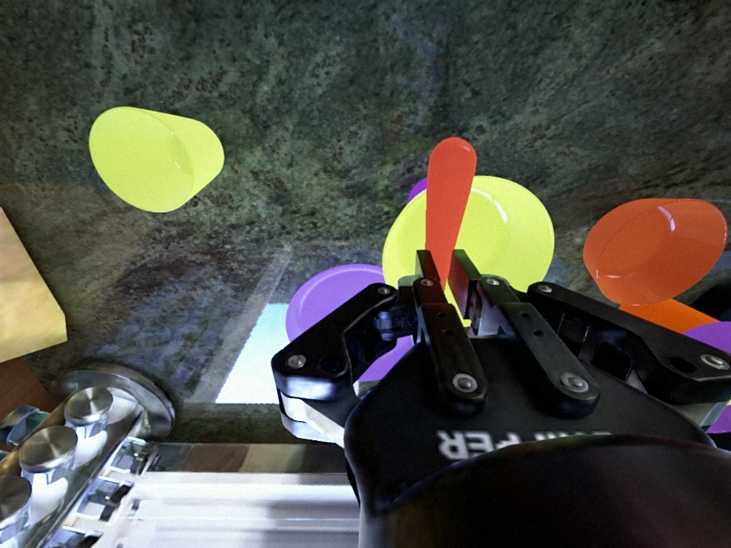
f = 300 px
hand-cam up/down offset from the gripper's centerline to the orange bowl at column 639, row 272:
90 mm down
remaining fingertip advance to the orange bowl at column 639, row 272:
177 mm
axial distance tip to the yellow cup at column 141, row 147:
132 mm
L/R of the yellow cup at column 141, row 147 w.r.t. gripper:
left
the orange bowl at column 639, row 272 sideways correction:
280 mm right
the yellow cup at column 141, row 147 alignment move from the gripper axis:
246 mm left, 50 mm up
